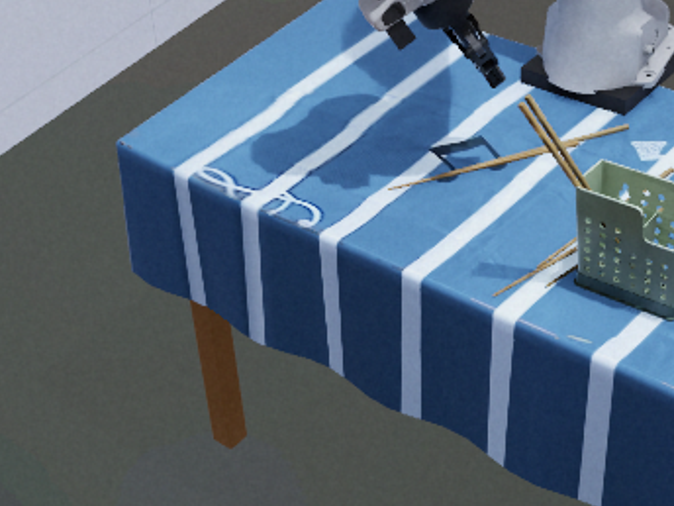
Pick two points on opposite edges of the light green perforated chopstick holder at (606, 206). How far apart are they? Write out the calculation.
Real size ≈ 13.7 cm
Edges: (619, 287), (654, 176)
Size in pixels = √((654 − 619)² + (287 − 176)²) = 116 px
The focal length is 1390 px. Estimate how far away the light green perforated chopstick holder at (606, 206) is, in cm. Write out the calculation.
Distance = focal length × real size ÷ size in pixels = 1390 × 13.7 ÷ 116 = 164.2 cm
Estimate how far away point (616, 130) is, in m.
1.901
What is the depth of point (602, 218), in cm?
158.3
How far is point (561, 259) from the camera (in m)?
1.714
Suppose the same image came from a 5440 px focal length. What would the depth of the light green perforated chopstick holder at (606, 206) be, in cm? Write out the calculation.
Distance = focal length × real size ÷ size in pixels = 5440 × 13.7 ÷ 116 = 642.5 cm
